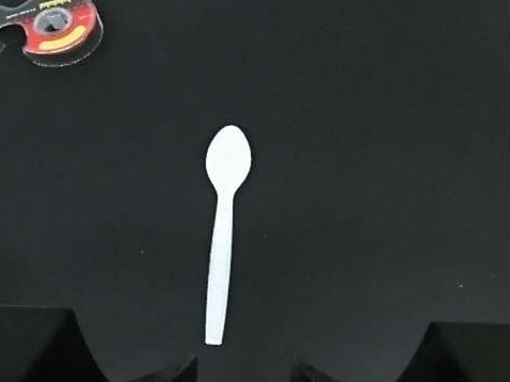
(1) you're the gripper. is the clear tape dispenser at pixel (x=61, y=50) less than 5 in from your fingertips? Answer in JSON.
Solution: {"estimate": false}
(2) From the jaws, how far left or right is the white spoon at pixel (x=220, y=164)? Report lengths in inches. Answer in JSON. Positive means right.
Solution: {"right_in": -0.7}
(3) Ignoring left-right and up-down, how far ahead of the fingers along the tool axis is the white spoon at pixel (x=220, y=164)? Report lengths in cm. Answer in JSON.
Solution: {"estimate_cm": 13.3}
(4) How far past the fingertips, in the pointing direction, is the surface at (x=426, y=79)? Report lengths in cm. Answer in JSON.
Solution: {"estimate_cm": 20.3}
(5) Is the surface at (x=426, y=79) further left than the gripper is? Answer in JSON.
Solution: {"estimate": false}
